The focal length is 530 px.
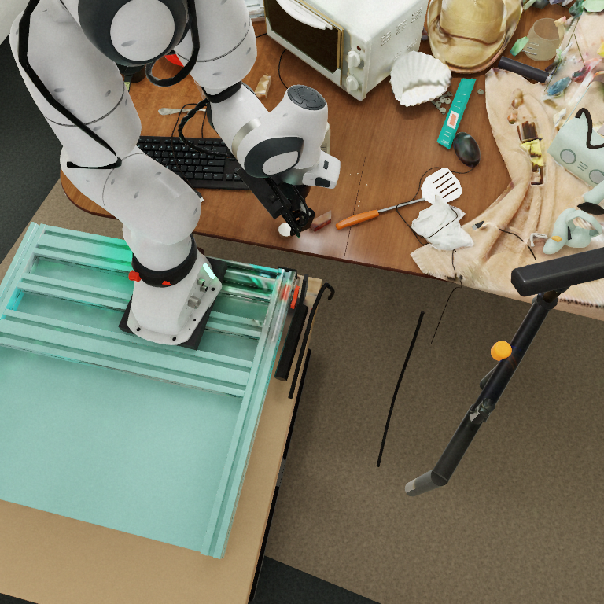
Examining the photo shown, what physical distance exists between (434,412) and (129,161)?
1.36 meters

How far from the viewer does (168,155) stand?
131.3 cm

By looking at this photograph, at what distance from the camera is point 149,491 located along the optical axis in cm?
103.4

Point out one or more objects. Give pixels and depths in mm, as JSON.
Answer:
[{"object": "green packet", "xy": [463, 90], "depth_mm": 1371}, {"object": "dark cylinder", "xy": [524, 68], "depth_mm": 1373}, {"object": "orange handled spatula", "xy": [430, 193], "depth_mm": 1260}, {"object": "white coffee filters", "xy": [419, 81], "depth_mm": 1399}, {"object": "translucent container", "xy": [546, 34], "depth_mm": 1427}, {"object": "white crumpled bag", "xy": [428, 226], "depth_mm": 1204}]

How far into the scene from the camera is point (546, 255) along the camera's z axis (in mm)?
1181

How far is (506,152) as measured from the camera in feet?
4.21

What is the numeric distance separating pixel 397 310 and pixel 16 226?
1.57m

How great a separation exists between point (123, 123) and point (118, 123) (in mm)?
10

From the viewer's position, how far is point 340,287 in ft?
6.57

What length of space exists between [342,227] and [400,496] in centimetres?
95.5

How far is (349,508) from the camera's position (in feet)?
5.56

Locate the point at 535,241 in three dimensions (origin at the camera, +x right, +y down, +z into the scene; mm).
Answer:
(525, -137, 1192)

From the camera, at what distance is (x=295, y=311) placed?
1125 mm

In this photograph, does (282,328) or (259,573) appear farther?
(259,573)

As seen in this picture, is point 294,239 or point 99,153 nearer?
point 99,153

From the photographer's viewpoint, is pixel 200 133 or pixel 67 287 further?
pixel 200 133

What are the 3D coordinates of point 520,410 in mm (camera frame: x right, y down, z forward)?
(738, 369, 1797)

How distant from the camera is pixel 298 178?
3.335 feet
